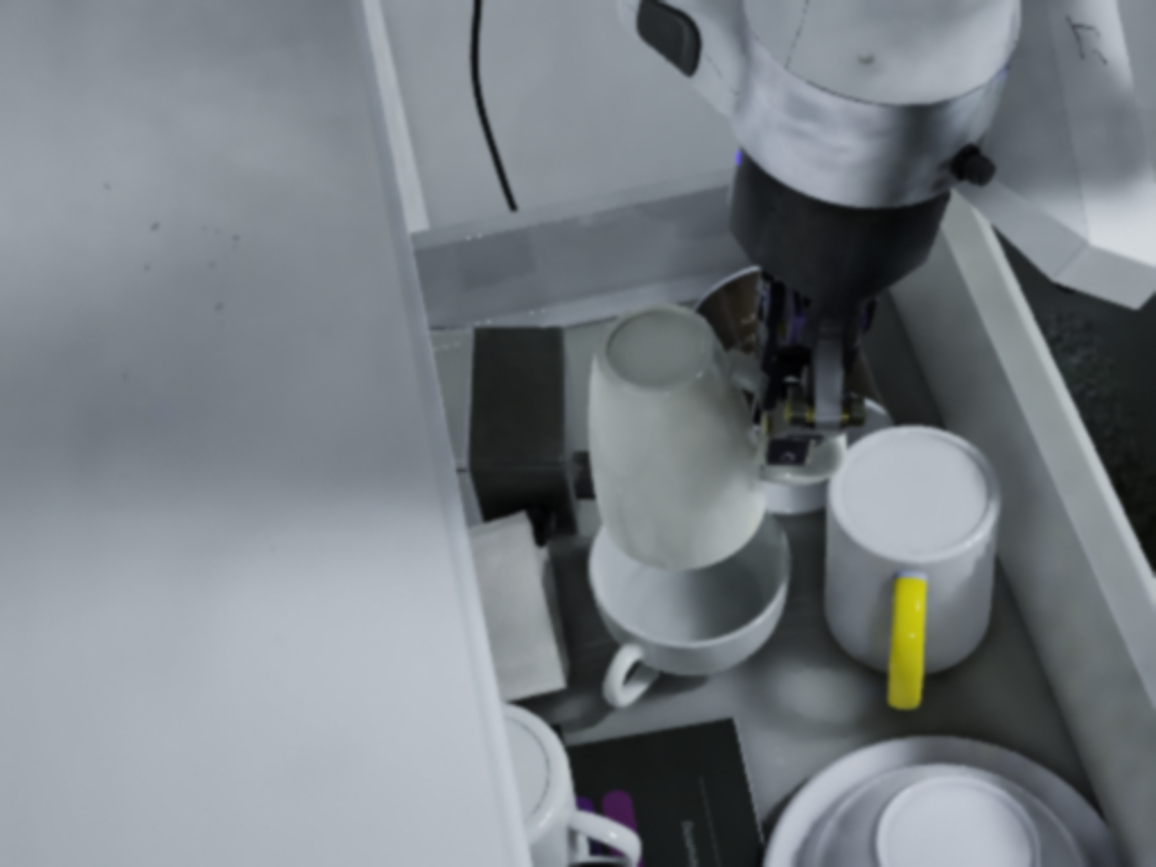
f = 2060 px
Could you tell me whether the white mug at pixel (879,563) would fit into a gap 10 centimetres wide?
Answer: yes
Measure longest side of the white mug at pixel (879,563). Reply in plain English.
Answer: around 13.3 centimetres
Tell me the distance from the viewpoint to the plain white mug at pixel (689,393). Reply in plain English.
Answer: I'd say 77.8 centimetres.
